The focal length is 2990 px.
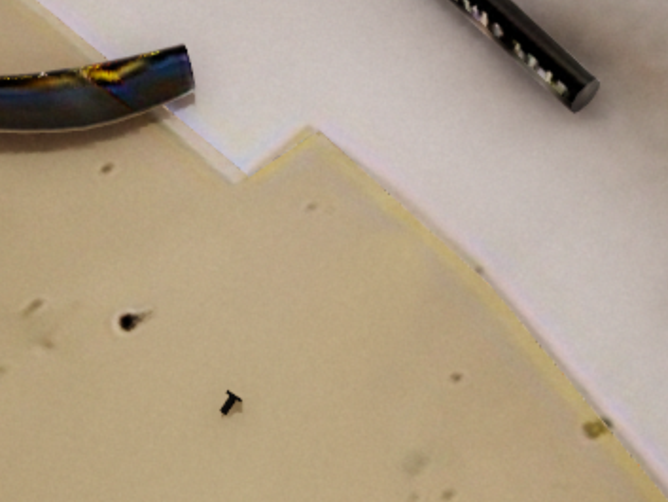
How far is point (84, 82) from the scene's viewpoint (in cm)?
70.7

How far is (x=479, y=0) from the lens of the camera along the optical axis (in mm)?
713

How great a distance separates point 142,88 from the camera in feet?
2.33

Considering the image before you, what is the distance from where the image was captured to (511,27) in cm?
70.8

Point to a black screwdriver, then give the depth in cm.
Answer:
(561,69), 70.2 cm

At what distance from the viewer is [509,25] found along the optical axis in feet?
2.33

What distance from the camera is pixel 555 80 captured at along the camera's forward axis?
0.70 meters

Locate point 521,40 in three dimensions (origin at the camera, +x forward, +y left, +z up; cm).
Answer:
(70.7, -4.4, 5.0)

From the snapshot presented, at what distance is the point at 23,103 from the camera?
0.71m

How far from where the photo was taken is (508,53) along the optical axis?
0.71m

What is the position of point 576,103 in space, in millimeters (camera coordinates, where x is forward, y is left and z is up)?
(702, -57, 35)
